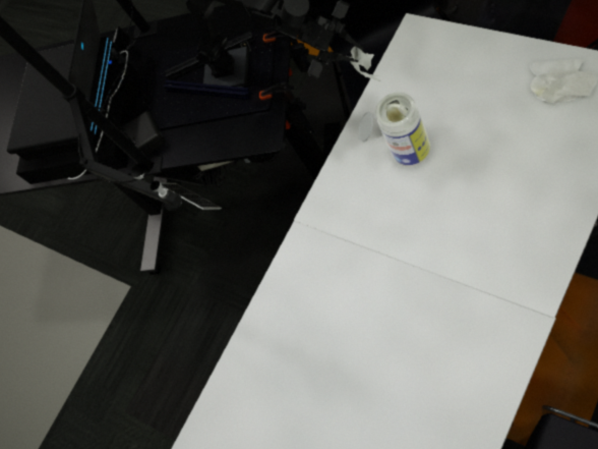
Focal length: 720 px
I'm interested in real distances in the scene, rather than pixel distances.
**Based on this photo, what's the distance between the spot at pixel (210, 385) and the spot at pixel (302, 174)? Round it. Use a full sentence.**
The spot at pixel (302, 174) lies at a distance from the spot at pixel (210, 385) of about 4 feet.

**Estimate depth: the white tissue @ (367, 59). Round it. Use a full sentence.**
From the viewpoint of this photo, the white tissue @ (367, 59) is 6 feet away.

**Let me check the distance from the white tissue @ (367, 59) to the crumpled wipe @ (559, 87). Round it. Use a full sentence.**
Between the white tissue @ (367, 59) and the crumpled wipe @ (559, 87), the distance is 2 feet.

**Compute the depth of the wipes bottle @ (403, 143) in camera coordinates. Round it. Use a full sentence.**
The wipes bottle @ (403, 143) sits 6 feet from the camera.

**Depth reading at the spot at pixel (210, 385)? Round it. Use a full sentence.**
In this image, the depth of the spot at pixel (210, 385) is roughly 6 feet.

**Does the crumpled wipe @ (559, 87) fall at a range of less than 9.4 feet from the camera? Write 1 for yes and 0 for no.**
1

